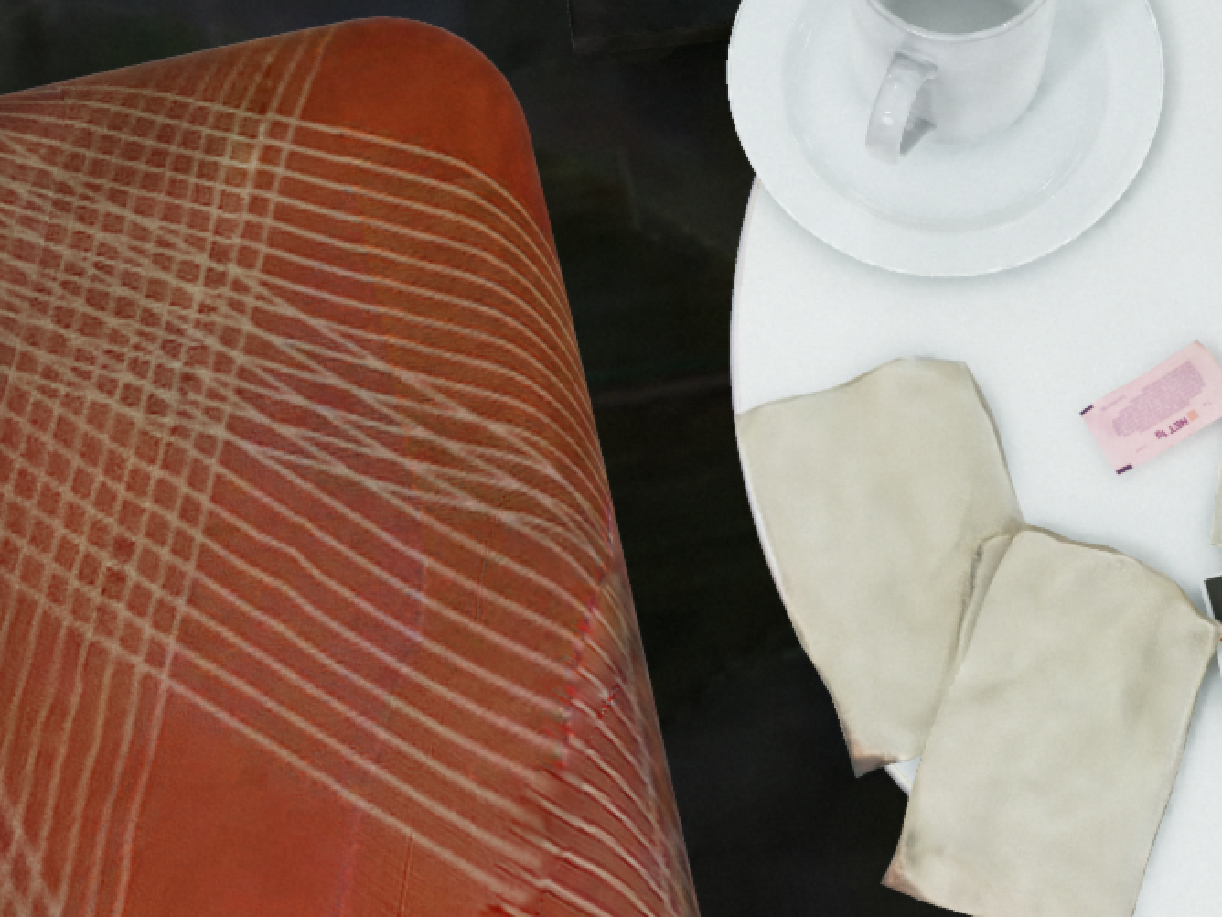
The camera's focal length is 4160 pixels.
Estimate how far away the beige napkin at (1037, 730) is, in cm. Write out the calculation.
Actual size ≈ 10.2 cm
Endpoints: (944, 699), (1176, 777)
Size in the image = √((1176 − 944)² + (777 − 699)²) = 245 px
Distance from the camera = focal length × actual size ÷ size in the image = 4160 × 10.2 ÷ 245 = 173.2 cm
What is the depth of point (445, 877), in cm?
198.7
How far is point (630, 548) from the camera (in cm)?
254.2
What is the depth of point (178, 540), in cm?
203.6
